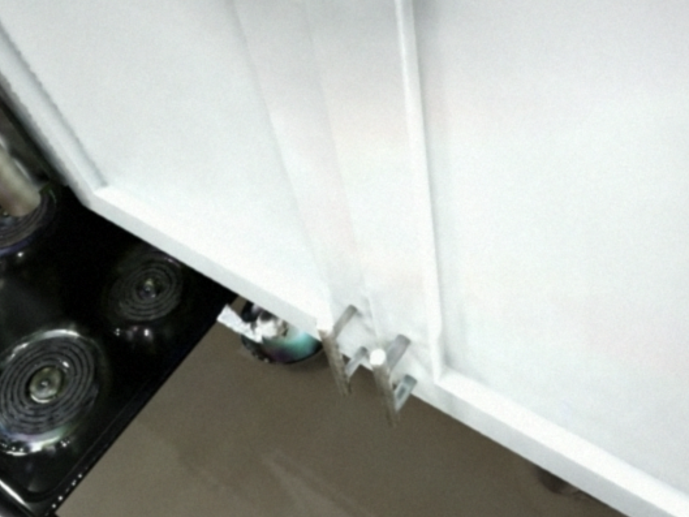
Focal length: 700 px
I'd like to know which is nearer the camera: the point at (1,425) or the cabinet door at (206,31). Going with the cabinet door at (206,31).
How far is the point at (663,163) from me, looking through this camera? I'd estimate 30.0 centimetres.
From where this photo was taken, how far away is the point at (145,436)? Approximately 118.3 centimetres.
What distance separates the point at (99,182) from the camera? I'd estimate 81.6 centimetres.
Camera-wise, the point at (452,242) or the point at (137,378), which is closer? The nearer one is the point at (452,242).
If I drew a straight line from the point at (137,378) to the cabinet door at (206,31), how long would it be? 93.0 centimetres
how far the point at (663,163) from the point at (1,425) approx 125.6 centimetres
